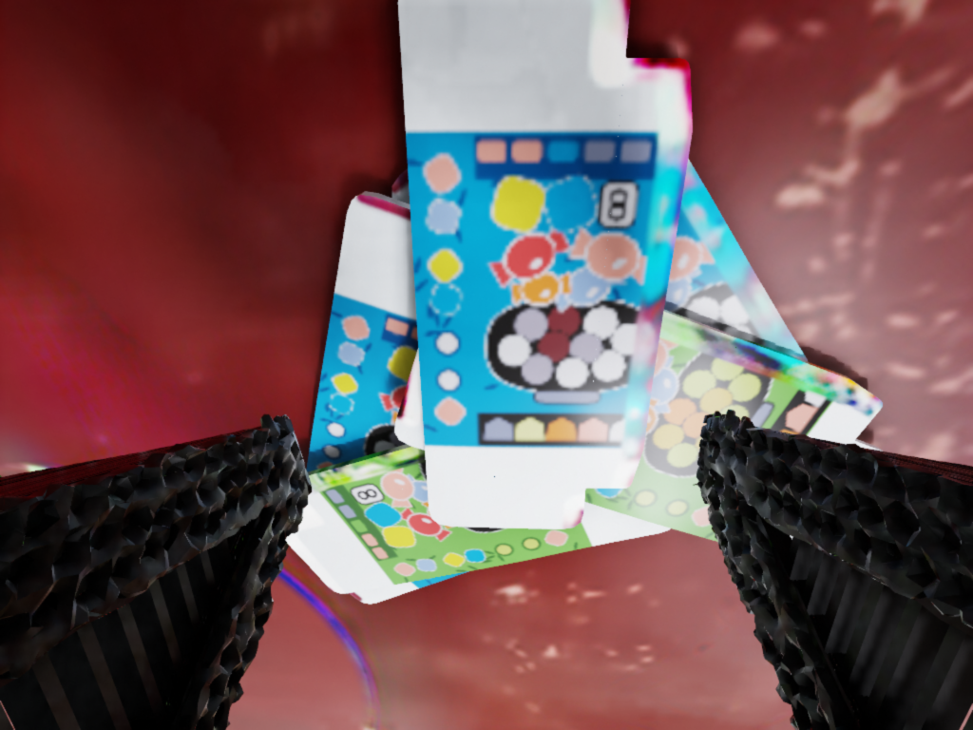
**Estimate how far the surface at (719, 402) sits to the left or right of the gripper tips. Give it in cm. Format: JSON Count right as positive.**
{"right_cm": 6}

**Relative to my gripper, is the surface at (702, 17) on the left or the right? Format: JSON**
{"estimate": "right"}

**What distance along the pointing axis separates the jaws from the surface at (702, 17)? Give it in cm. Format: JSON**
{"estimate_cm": 3}

